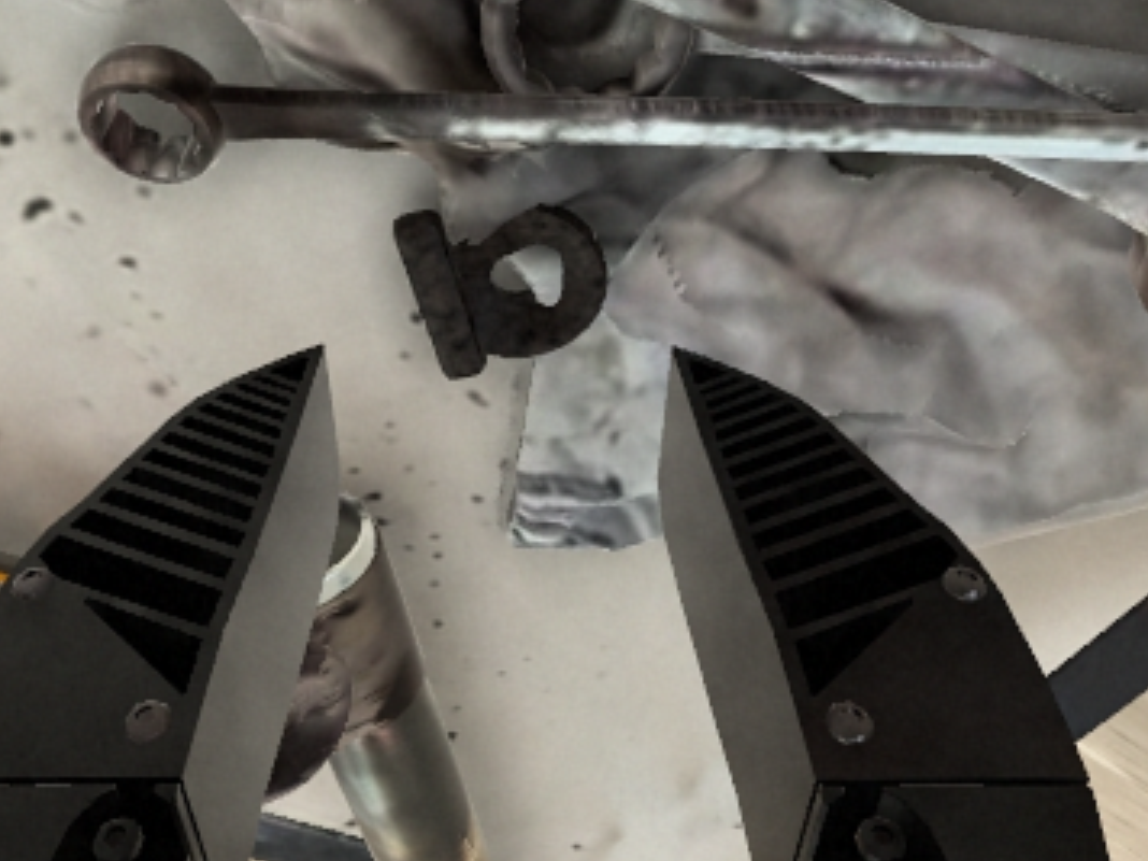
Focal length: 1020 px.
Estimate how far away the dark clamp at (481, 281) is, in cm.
17.5
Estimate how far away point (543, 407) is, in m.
0.197
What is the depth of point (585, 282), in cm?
17.7
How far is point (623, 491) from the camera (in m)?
0.203
